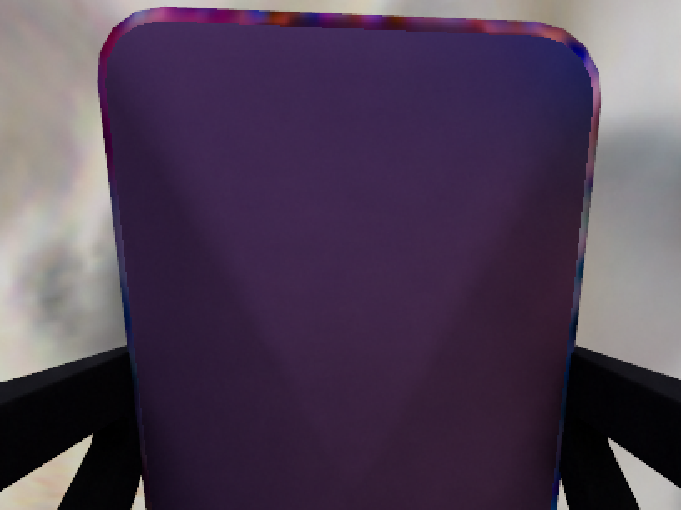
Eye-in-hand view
Of the spot at [317, 400] and the spot at [660, 487], the one sitting further away is the spot at [660, 487].
From the lens, the spot at [221, 27] is about 91 millimeters away.
Measured from the camera, the spot at [648, 30] is 182 millimeters away.
Looking through the camera, the spot at [15, 74] is about 161 millimeters away.
The 3D distance between the spot at [648, 30] and the spot at [15, 74] comes to 166 millimeters.
Seen from the camera, the spot at [197, 85] lies at a depth of 94 millimeters.
Seen from the camera, the spot at [419, 370] lies at a depth of 108 millimeters.
